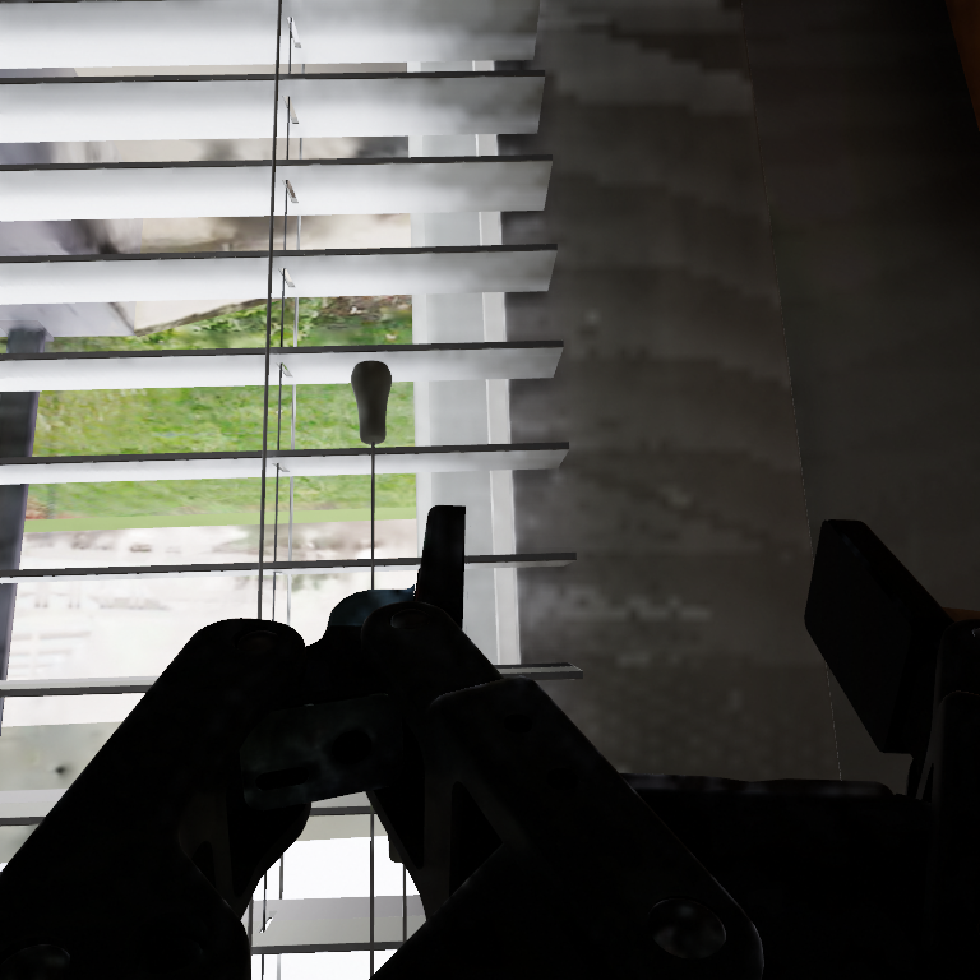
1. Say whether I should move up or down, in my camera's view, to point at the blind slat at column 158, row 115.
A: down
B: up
B
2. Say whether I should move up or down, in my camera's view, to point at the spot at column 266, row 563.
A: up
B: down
B
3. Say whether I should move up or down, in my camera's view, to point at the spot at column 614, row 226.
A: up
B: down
A
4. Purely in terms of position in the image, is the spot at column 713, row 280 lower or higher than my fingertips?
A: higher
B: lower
A
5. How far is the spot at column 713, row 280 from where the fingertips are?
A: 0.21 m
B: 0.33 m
B
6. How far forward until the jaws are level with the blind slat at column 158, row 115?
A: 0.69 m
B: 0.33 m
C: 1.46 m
B
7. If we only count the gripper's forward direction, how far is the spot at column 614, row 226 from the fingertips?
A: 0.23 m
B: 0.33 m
B
